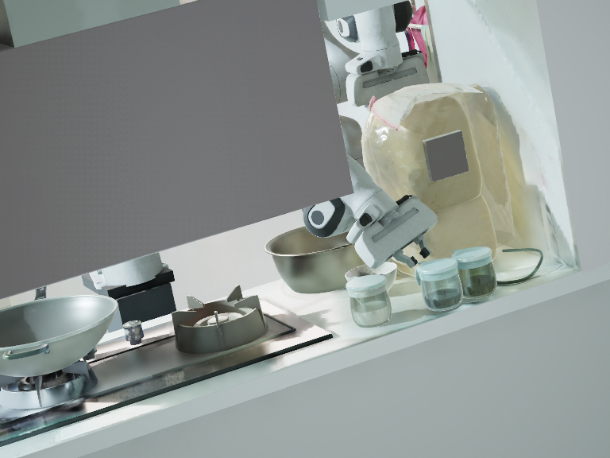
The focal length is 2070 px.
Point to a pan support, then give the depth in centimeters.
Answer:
(201,344), 435.4 centimeters

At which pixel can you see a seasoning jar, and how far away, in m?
(368, 288), 4.321 m

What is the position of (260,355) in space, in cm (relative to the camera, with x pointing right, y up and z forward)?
(-9.1, -26.2, 428.1)

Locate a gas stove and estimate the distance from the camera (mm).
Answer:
[128, 374], 4326 mm

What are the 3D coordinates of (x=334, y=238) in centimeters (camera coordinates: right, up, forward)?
(6.9, -2.1, 483.2)

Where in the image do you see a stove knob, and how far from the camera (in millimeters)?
(134, 331), 4510 millimeters

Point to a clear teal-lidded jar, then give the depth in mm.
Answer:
(438, 279), 4344 mm

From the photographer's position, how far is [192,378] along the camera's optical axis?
4227 mm

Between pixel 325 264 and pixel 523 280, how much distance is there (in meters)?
0.456

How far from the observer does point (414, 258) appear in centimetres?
441.2

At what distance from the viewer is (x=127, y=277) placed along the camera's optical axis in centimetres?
496.7

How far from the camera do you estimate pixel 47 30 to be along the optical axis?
3900 millimetres

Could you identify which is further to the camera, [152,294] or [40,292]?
[152,294]

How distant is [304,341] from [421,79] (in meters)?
0.854

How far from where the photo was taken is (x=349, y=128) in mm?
5147

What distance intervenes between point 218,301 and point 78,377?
406 millimetres

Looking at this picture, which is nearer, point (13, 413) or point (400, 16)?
point (13, 413)

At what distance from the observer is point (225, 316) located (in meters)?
4.445

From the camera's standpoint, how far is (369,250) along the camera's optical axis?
437.3cm

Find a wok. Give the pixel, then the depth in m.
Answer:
(53, 322), 4.421 m

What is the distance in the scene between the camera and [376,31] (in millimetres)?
4782

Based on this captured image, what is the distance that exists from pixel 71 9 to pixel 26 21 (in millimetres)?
91

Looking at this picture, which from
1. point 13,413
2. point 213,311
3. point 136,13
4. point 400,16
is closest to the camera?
point 136,13
